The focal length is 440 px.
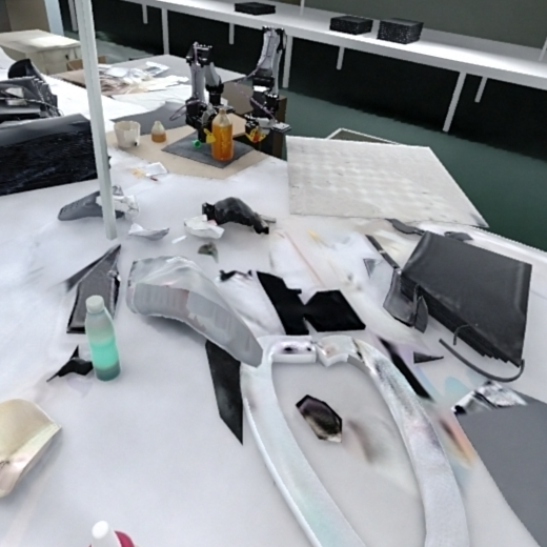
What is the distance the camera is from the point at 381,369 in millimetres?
1029

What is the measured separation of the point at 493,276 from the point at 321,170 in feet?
2.959

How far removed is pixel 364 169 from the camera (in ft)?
6.455

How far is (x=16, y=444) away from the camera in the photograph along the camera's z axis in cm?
78.9

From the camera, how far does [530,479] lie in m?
0.892

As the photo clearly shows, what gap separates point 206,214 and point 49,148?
0.631m

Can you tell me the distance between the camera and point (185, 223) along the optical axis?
54.13 inches

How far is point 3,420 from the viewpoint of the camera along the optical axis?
32.06 inches

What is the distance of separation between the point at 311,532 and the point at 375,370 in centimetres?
37.8

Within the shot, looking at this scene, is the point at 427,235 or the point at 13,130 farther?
the point at 13,130

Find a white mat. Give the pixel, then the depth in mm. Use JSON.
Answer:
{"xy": [338, 191], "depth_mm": 1777}

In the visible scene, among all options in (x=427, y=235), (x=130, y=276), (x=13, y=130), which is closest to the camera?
(x=130, y=276)

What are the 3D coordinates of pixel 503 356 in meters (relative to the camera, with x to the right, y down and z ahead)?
(0.546, 0.192, 1.059)

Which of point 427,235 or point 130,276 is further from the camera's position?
point 427,235

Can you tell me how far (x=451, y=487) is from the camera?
832 millimetres

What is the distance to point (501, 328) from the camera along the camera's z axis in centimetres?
111.5

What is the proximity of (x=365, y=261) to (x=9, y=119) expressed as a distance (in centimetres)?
146.5

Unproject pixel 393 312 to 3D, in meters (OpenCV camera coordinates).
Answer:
(0.336, 0.106, 1.237)

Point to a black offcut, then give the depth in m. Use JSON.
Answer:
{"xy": [319, 309], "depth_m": 1.206}

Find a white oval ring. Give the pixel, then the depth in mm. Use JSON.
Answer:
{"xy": [295, 478], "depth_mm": 815}
